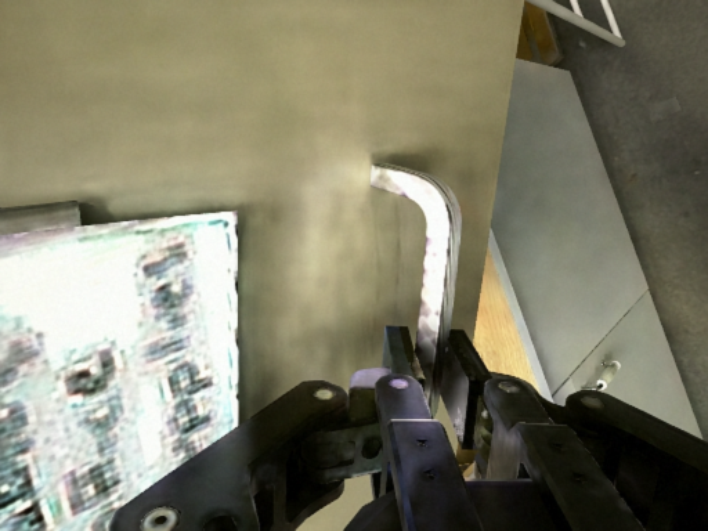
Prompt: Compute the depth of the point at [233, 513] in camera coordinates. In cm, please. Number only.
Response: 8.2

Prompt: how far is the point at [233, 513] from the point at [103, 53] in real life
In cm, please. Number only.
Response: 8.4

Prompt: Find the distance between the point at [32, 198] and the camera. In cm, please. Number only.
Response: 8.9

